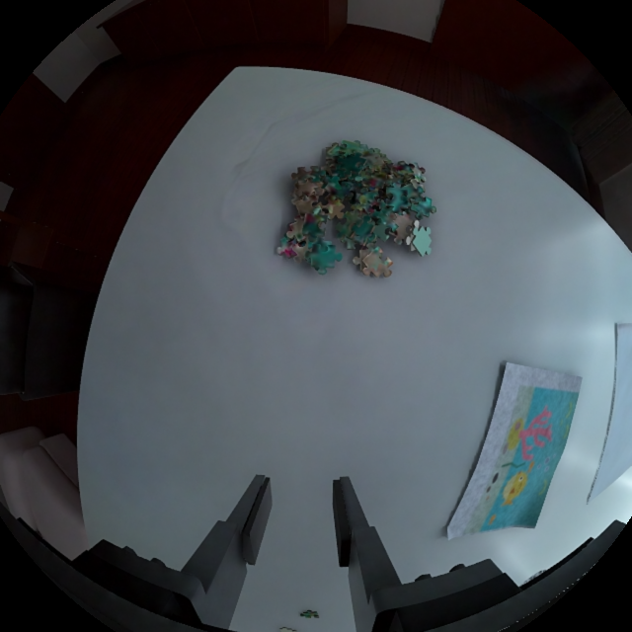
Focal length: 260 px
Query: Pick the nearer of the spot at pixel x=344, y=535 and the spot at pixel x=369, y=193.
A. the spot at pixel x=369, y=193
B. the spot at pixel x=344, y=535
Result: B
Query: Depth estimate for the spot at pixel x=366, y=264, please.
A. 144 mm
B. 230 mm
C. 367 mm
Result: A
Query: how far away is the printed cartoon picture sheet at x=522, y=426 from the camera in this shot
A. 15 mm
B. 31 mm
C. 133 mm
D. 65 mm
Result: C
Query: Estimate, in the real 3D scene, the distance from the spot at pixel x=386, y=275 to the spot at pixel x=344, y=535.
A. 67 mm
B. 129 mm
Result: B
